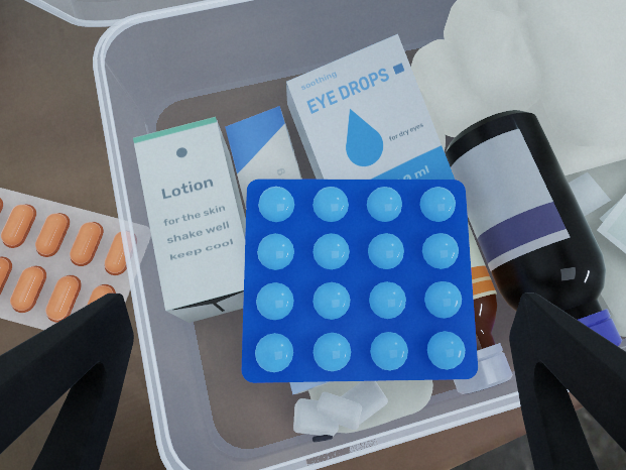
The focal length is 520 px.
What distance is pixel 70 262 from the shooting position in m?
0.20

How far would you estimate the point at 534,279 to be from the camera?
0.16m

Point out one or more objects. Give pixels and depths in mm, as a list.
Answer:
- small white blocks [355,408]: 162 mm
- blue pill strip [406,246]: 169 mm

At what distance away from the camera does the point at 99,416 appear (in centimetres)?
10.4

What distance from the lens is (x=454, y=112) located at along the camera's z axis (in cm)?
19.9

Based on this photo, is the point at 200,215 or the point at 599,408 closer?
the point at 599,408

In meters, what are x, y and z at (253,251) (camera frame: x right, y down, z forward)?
(-0.019, 0.005, 0.170)

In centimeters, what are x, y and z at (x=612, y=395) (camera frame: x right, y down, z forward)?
(4.5, 2.4, 7.4)

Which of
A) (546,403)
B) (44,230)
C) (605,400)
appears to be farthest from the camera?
(44,230)

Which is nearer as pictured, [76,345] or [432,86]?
[76,345]

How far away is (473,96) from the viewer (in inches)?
7.76

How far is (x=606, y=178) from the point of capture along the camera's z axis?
0.20m

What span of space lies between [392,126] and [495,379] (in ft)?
0.30

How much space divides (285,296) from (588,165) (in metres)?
0.13

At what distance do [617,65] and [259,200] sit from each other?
0.13 metres

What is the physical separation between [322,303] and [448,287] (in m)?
0.04

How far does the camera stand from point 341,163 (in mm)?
176

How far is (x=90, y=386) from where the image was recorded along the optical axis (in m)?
0.10
